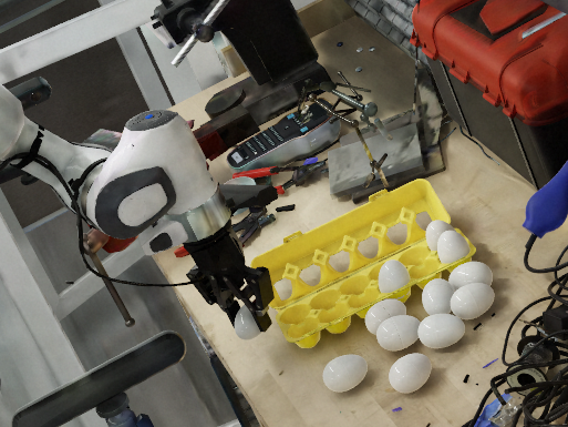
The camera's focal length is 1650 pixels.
The white egg at (241,321) lies at a distance from the spot at (221,69) of about 103 centimeters.
Measured from the camera, the yellow egg carton at (374,221) is 248 centimeters away.
Between the yellow egg carton at (374,221) and the spot at (262,404), the distance is 37 centimeters.
